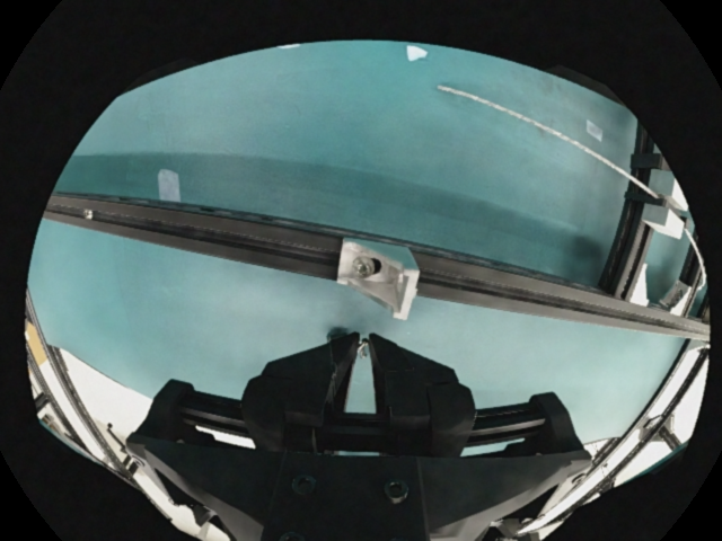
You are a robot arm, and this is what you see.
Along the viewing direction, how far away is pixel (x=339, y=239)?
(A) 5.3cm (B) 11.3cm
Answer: B
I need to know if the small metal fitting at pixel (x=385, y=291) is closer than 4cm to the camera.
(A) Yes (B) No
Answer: B
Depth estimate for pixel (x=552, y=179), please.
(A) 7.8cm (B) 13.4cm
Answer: B
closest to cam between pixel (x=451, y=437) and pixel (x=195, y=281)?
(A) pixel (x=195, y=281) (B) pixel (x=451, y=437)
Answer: B
